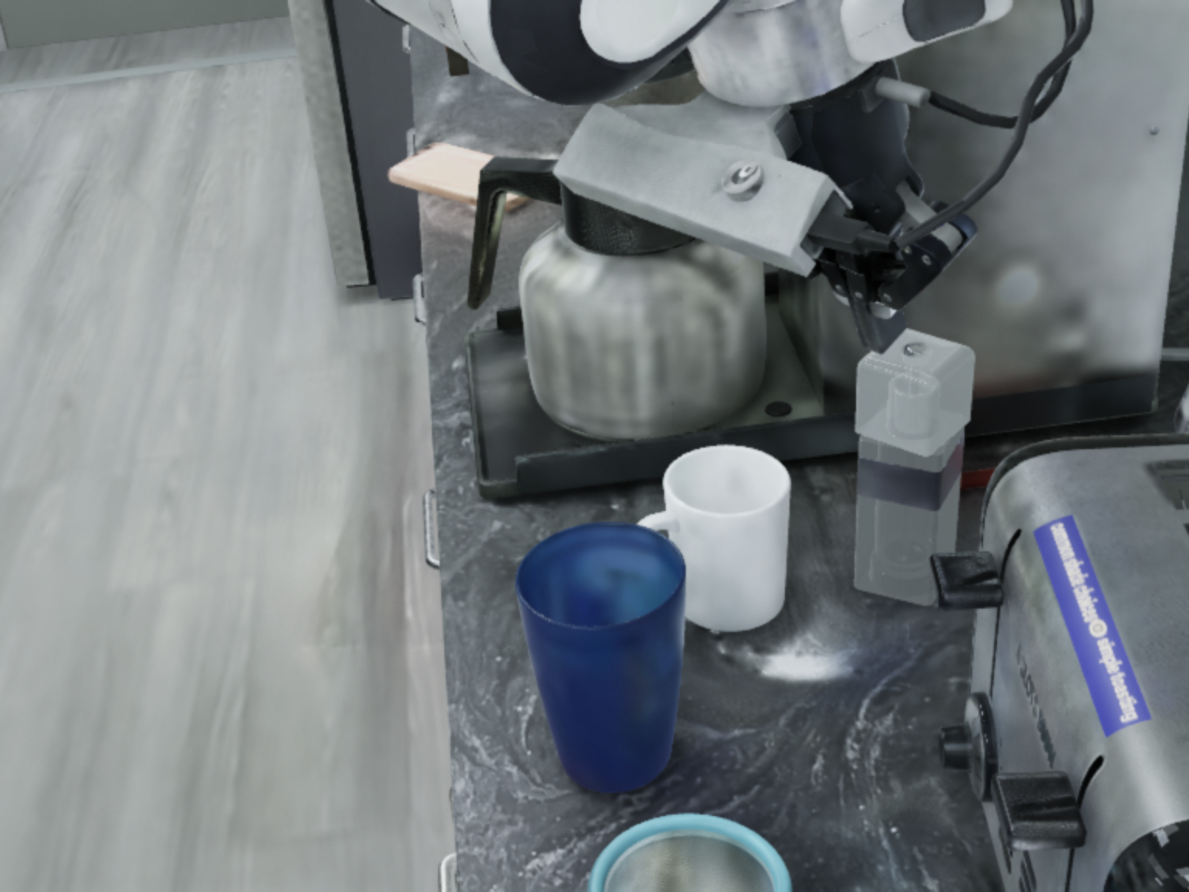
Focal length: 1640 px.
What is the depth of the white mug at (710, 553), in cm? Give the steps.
Real span: about 10.5 cm
Edges: (707, 628), (716, 446)
Span in pixels = sqrt((716 - 707)^2 + (628 - 446)^2) = 182 px
Distance = focal length * real span / span in pixels = 1640 * 10.5 / 182 = 94.6 cm
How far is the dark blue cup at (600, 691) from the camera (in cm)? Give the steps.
Real span: about 13.7 cm
Edges: (600, 522), (600, 792)
Span in pixels = 792 - 522 = 270 px
Distance = focal length * real span / span in pixels = 1640 * 13.7 / 270 = 83.2 cm
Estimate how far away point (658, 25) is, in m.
0.58
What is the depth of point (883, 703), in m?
0.88
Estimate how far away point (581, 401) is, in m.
1.09
